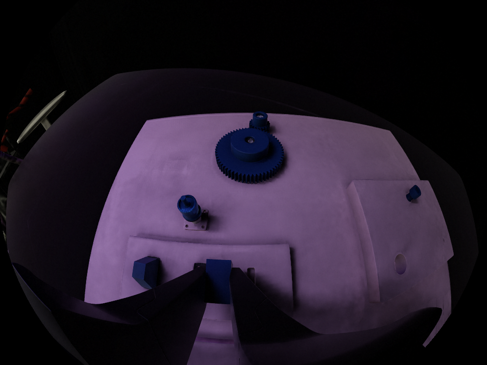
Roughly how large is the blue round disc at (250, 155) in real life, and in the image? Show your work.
Actual size ≈ 5.9 cm
Edges: (215, 155), (283, 155)
Size in pixels = 283 - 215 = 68 px
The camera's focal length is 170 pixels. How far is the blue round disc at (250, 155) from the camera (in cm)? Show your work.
Distance = focal length × actual size / size in pixels = 170 × 5.9 / 68 = 14.8 cm
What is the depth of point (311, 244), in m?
0.110
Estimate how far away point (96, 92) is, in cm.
34.8
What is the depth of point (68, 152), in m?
0.186
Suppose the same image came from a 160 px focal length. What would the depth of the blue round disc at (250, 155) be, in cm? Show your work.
Distance = focal length × actual size / size in pixels = 160 × 5.9 / 68 = 13.9 cm
